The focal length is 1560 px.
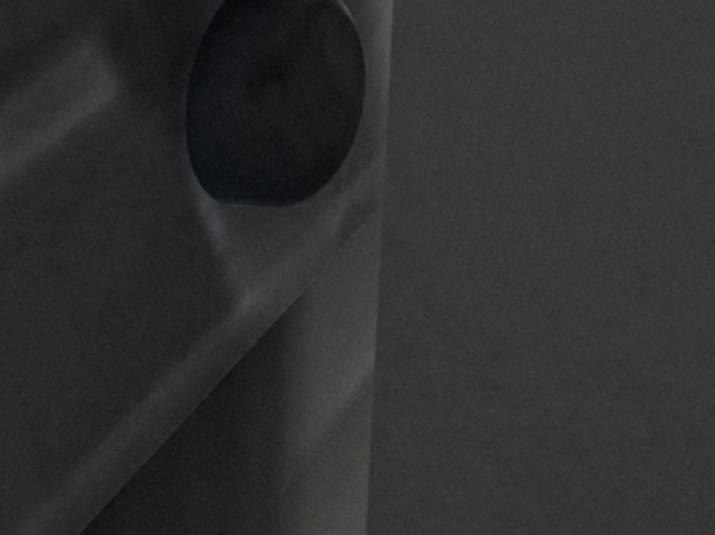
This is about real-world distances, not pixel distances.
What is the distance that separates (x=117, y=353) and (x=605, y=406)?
0.128 metres

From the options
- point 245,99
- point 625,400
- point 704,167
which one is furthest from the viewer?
point 245,99

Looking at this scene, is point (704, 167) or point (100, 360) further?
point (100, 360)

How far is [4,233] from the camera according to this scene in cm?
25.4

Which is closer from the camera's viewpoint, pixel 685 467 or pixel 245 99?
pixel 685 467

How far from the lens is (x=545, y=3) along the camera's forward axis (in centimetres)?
15.5

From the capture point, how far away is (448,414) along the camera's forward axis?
0.661ft

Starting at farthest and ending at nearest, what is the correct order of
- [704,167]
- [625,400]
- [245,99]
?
[245,99], [625,400], [704,167]

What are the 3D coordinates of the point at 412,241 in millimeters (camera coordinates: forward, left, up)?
(186, -6, 3)

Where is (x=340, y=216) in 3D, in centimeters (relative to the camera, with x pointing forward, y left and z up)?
(35.4, 0.4, 1.2)

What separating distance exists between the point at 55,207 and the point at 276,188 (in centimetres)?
4.9

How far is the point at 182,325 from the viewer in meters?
0.307

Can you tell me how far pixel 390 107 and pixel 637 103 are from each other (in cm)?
3.1

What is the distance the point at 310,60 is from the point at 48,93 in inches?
2.35

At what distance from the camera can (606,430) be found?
188 millimetres

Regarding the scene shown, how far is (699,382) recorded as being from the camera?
17.5 centimetres

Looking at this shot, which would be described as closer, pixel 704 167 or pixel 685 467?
pixel 704 167

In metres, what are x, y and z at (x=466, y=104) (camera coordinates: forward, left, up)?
(0.169, -0.012, 0.018)

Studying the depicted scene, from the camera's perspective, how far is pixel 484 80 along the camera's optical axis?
0.165 meters

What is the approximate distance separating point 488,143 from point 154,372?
146 mm

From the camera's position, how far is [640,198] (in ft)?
0.537

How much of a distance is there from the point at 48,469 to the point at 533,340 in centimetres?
12.5

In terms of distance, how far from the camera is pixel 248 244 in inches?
12.61
